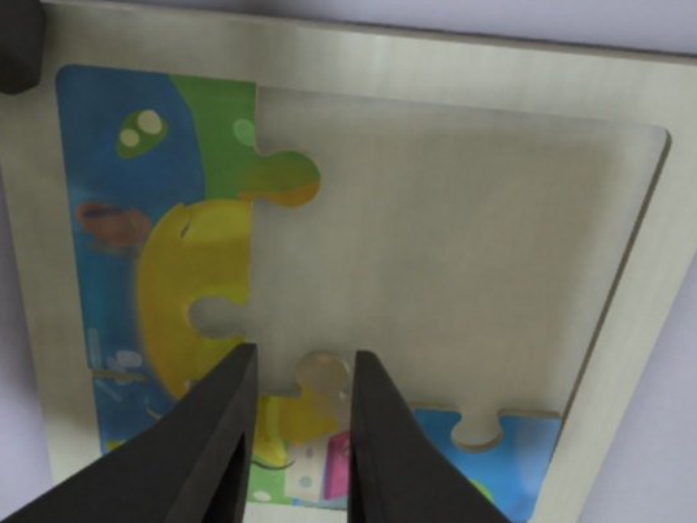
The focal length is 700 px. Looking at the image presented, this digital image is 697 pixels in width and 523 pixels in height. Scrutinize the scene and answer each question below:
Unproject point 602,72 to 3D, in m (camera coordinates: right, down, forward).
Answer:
(0.034, -0.026, 0.097)

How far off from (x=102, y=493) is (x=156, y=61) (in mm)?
59

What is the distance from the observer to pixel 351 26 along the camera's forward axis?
0.319ft

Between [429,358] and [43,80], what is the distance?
0.08 meters

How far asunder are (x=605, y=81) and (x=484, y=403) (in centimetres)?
6.3

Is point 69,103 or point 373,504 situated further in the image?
point 69,103

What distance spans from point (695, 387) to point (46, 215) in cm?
11.9

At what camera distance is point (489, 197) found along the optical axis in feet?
0.36

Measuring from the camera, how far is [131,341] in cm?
12.4

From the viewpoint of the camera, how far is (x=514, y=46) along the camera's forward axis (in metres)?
0.10

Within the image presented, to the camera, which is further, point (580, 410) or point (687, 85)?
point (580, 410)

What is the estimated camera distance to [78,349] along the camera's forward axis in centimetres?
12.5

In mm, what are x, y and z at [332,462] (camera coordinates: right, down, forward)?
(-3, 40, 139)

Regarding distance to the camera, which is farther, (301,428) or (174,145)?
(301,428)

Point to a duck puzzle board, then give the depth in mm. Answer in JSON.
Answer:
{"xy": [588, 206], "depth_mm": 111}

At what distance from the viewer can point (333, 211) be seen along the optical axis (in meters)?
0.11

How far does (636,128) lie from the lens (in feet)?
0.34

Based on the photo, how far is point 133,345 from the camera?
0.12m
